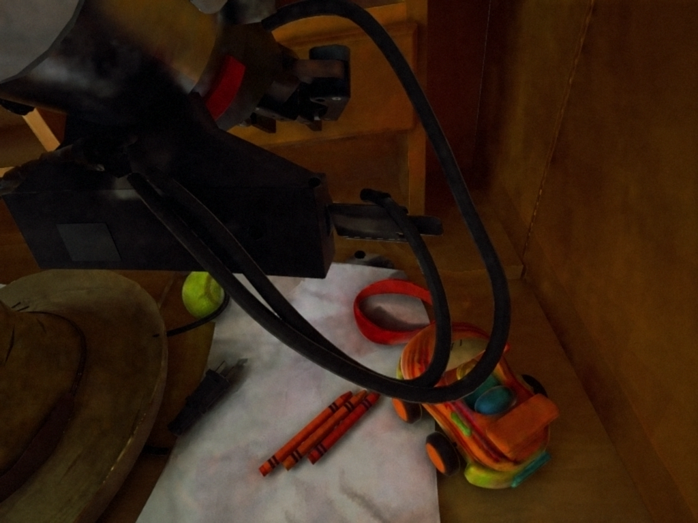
From the lens, the orange crayon at x=316, y=434 is about 28.5 cm away.
In the comparison between the orange toy car at x=518, y=423 and the red ring at x=390, y=285, the closer to the camera is the orange toy car.
From the viewpoint of this photo, point x=649, y=472 is 22.7 cm away.
Point x=43, y=37 lies at roughly 8.4 cm from the camera.
